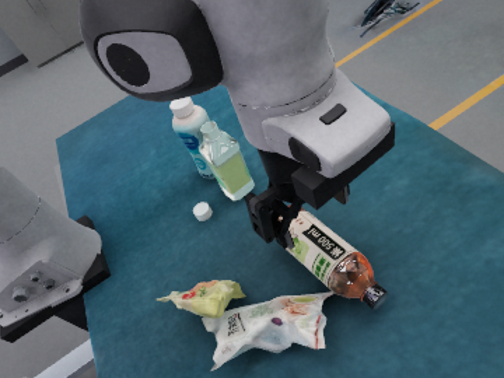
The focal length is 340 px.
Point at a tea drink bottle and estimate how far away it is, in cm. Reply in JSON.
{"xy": [335, 272], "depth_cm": 44.6}
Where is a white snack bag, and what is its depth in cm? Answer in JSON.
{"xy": [244, 331], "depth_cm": 44.0}
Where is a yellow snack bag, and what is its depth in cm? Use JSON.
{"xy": [193, 300], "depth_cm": 45.7}
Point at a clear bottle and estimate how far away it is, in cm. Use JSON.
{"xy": [233, 171], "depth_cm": 60.0}
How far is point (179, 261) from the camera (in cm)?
60.7
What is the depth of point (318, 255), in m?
0.466
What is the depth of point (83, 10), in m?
0.227
